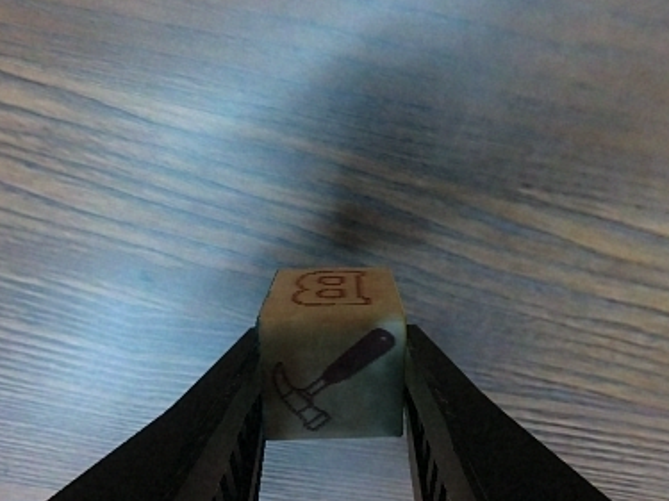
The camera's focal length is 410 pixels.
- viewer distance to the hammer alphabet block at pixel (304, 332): 3.2 in
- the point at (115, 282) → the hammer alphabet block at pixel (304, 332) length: 3.8 in
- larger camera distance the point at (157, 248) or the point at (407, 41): the point at (157, 248)
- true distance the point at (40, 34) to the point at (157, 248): 2.8 in
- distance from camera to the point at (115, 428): 6.6 in
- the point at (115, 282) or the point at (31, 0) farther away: the point at (115, 282)
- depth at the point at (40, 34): 4.7 in
